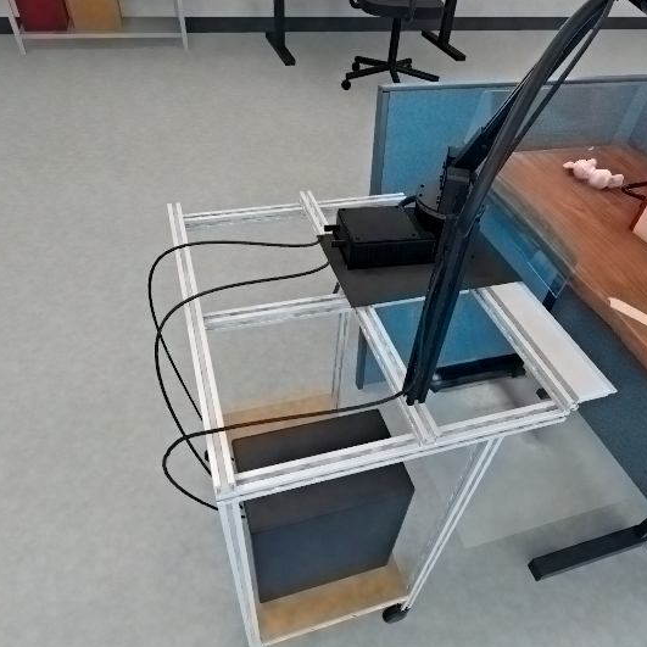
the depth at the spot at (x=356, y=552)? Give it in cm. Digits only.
83.1
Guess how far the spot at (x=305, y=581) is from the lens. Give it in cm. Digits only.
85.6
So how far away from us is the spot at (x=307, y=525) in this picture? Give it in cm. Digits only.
70.2
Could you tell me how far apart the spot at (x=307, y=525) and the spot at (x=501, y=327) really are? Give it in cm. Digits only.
38.7
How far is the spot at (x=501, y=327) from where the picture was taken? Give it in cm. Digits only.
64.7
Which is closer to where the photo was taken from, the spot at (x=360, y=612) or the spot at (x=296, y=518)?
spot at (x=296, y=518)
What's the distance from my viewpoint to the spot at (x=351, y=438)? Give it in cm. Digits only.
78.8
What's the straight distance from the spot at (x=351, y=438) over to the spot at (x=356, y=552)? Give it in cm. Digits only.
21.4
